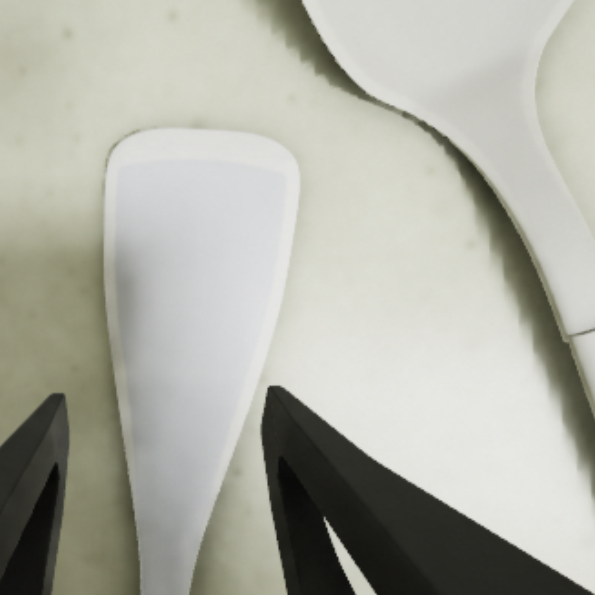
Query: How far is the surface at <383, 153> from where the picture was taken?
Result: 199 mm
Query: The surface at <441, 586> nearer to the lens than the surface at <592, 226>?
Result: yes
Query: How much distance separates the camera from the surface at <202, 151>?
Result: 182 mm
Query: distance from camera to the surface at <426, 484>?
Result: 207 mm
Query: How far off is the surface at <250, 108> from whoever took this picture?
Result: 191 mm
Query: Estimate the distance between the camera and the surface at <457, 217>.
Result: 204 mm
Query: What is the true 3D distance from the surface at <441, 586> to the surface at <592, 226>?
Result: 182 mm
